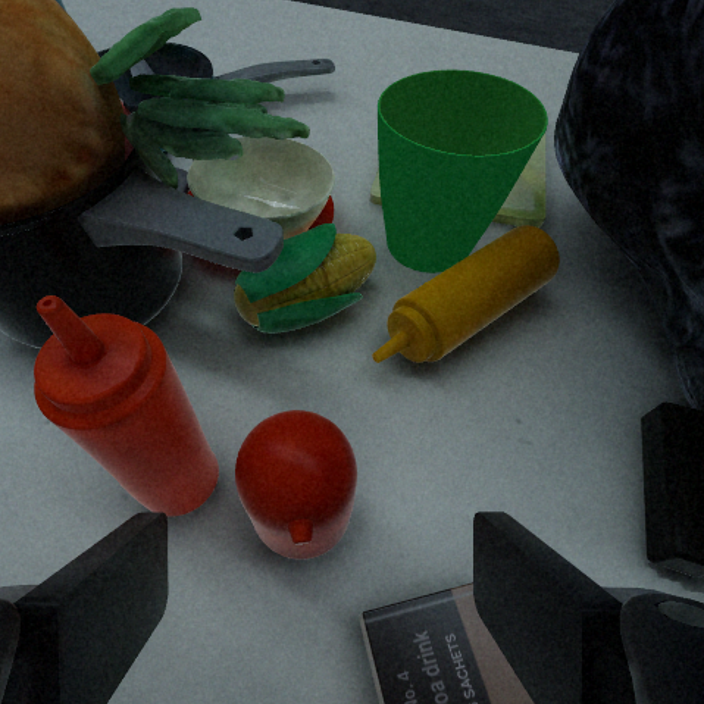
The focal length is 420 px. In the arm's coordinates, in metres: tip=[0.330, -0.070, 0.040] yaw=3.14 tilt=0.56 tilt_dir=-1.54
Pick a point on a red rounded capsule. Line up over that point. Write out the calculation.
Red rounded capsule: at (291, 519)
Going straight down, the gripper lands at: (326, 582)
Offset right in the picture: about -0.010 m
Offset up in the picture: about 0.012 m
Picture right, in the arm's axes = (cos(yaw), sin(yaw)) = (cos(3.14), sin(3.14)) = (-1.000, 0.002)
Picture up, in the arm's axes = (-sin(yaw), cos(yaw)) = (-0.002, -1.000)
Move = offset right * picture right + offset up * picture up = -0.010 * (-1.000, 0.002) + 0.012 * (-0.002, -1.000) = (0.010, -0.012) m
Goal = tip + move = (0.330, -0.070) + (0.010, -0.012) = (0.340, -0.082) m
Length of the move = sqrt(0.010^2 + (-0.012)^2) = 0.016 m
Already lined up (within 0.02 m)? 0.016 < 0.02, so yes
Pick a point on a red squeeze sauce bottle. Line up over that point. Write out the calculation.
Red squeeze sauce bottle: at (140, 415)
Going straight down, the gripper lands at: (326, 582)
Offset right in the picture: about -0.048 m
Offset up in the picture: about 0.032 m
Picture right, in the arm's axes = (cos(yaw), sin(yaw)) = (cos(3.14), sin(3.14)) = (-1.000, 0.002)
Picture up, in the arm's axes = (-sin(yaw), cos(yaw)) = (-0.002, -1.000)
Move = offset right * picture right + offset up * picture up = -0.048 * (-1.000, 0.002) + 0.032 * (-0.002, -1.000) = (0.048, -0.032) m
Goal = tip + move = (0.330, -0.070) + (0.048, -0.032) = (0.378, -0.102) m
Length of the move = sqrt(0.048^2 + (-0.032)^2) = 0.058 m
Already lined up (within 0.02 m)? 0.058 >= 0.02, so no
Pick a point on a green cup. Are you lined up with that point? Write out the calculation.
Green cup: at (426, 133)
Going straight down, the gripper lands at: (326, 582)
Offset right in the picture: about 0.058 m
Offset up in the picture: about 0.224 m
Picture right, in the arm's axes = (cos(yaw), sin(yaw)) = (cos(3.14), sin(3.14)) = (-1.000, 0.002)
Picture up, in the arm's axes = (-sin(yaw), cos(yaw)) = (-0.002, -1.000)
Move = offset right * picture right + offset up * picture up = 0.058 * (-1.000, 0.002) + 0.224 * (-0.002, -1.000) = (-0.058, -0.224) m
Goal = tip + move = (0.330, -0.070) + (-0.058, -0.224) = (0.272, -0.294) m
Length of the move = sqrt((-0.058)^2 + (-0.224)^2) = 0.231 m
Lined up (within 0.02 m)? 0.231 >= 0.02, so no
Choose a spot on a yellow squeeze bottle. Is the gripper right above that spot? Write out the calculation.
Yellow squeeze bottle: at (526, 252)
Going straight down, the gripper lands at: (326, 582)
Offset right in the picture: about 0.101 m
Offset up in the picture: about 0.145 m
Picture right, in the arm's axes = (cos(yaw), sin(yaw)) = (cos(3.14), sin(3.14)) = (-1.000, 0.002)
Picture up, in the arm's axes = (-sin(yaw), cos(yaw)) = (-0.002, -1.000)
Move = offset right * picture right + offset up * picture up = 0.101 * (-1.000, 0.002) + 0.145 * (-0.002, -1.000) = (-0.101, -0.145) m
Goal = tip + move = (0.330, -0.070) + (-0.101, -0.145) = (0.229, -0.215) m
Length of the move = sqrt((-0.101)^2 + (-0.145)^2) = 0.177 m
Lined up (within 0.02 m)? 0.177 >= 0.02, so no
